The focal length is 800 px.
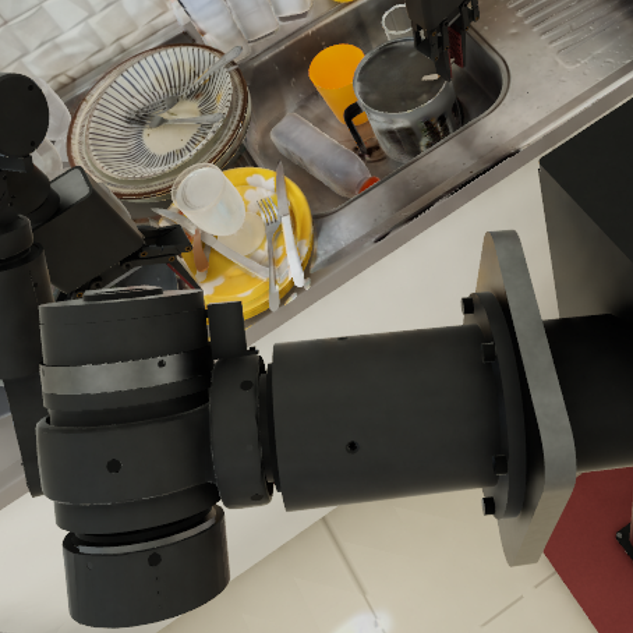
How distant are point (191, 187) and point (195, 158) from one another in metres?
0.176

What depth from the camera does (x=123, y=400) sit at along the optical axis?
1.375 ft

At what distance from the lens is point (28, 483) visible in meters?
0.746

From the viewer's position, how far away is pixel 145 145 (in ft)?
4.023

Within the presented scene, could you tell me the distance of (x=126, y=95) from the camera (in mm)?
1259

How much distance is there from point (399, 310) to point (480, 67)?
398 mm

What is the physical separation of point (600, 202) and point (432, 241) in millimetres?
774

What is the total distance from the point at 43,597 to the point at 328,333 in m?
0.654

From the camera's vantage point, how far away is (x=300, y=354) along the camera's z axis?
0.438 meters

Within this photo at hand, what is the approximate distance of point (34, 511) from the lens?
47.28 inches

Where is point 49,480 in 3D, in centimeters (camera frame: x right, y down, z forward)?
(-13.0, 8.1, 43.3)

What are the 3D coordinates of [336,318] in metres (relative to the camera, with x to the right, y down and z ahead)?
(0.035, 0.001, 1.193)

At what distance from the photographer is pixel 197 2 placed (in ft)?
3.838

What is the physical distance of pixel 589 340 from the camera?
42.7 centimetres

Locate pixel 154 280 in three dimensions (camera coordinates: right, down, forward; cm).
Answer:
(-19.7, -4.8, 104.9)

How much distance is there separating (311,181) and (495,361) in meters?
0.924

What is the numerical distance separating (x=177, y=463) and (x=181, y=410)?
27mm

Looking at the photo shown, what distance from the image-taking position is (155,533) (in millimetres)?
435
